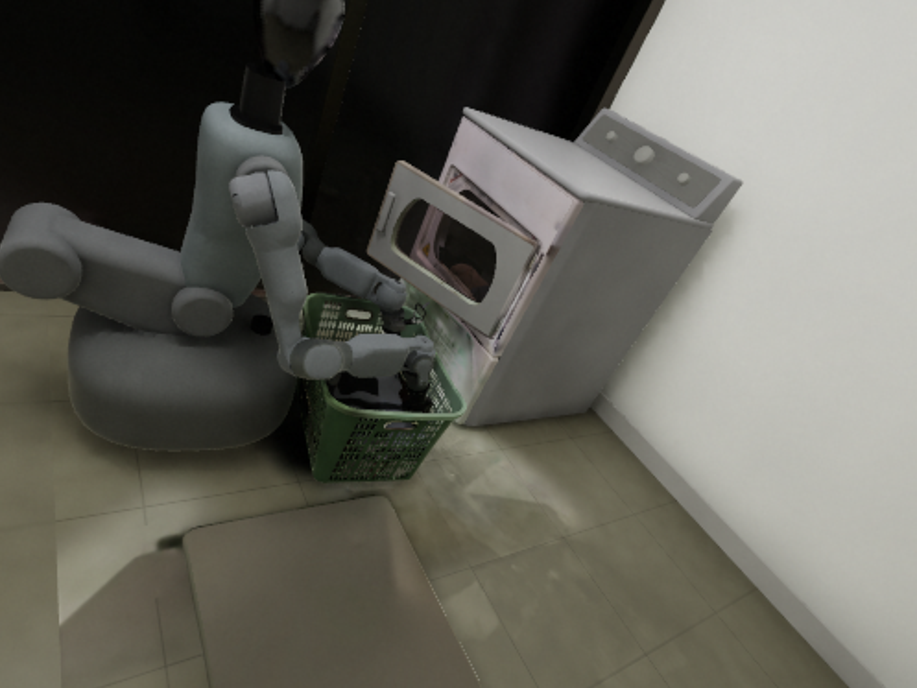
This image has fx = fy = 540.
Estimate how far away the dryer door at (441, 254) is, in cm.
187.7
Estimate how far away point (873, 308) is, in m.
1.622
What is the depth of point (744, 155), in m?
1.908
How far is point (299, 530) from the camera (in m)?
1.370
